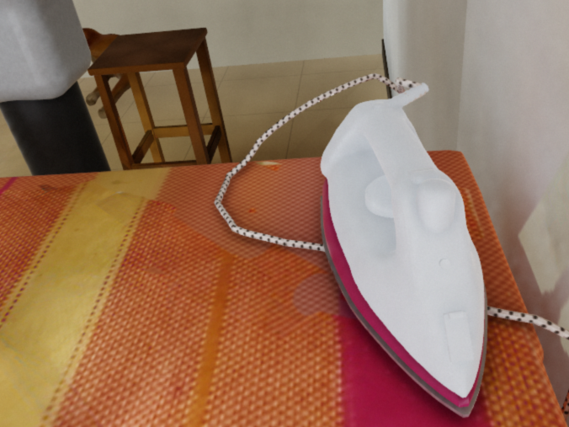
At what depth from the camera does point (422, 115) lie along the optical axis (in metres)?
1.30

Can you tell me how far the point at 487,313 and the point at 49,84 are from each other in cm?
72.8

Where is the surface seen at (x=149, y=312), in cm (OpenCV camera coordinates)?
(-9.8, 7.1, 39.1)

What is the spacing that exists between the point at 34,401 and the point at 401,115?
31.4 cm

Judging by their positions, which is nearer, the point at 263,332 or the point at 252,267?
the point at 263,332

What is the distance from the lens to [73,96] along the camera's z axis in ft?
2.95

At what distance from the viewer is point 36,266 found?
1.483 feet

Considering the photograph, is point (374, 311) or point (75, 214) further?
point (75, 214)

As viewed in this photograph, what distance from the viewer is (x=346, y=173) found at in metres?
0.42

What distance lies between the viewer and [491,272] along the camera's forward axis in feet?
1.24

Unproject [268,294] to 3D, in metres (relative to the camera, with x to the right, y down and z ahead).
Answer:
(-0.011, 0.059, 0.389)

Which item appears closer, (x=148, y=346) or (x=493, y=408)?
(x=493, y=408)

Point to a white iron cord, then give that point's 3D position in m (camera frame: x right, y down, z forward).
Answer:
(229,221), at (-0.046, 0.006, 0.453)

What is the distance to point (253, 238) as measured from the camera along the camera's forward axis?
1.457ft

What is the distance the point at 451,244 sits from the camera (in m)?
0.29

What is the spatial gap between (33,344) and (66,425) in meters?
0.08

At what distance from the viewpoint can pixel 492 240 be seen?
0.40 meters

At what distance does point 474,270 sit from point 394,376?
0.267 feet
